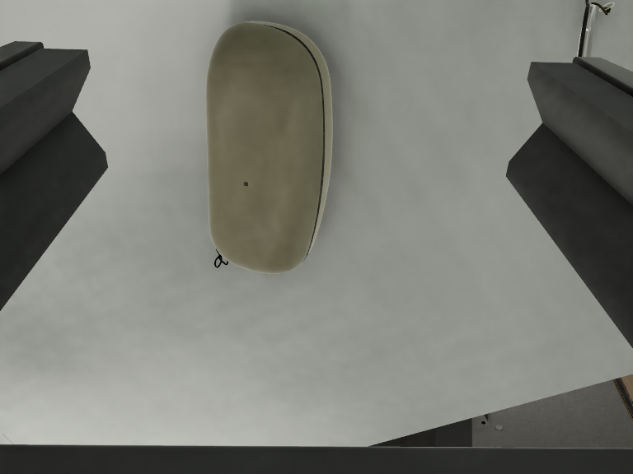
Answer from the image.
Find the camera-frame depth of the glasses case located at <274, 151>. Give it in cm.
About 31.9cm from the camera.
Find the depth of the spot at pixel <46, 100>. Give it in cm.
About 7.7cm from the camera.
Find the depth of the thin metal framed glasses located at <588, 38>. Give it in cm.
About 30.5cm from the camera.
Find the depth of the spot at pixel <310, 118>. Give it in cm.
About 31.7cm from the camera.
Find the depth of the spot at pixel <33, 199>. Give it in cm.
About 7.8cm from the camera.
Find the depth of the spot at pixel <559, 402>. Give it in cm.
About 86.3cm from the camera.
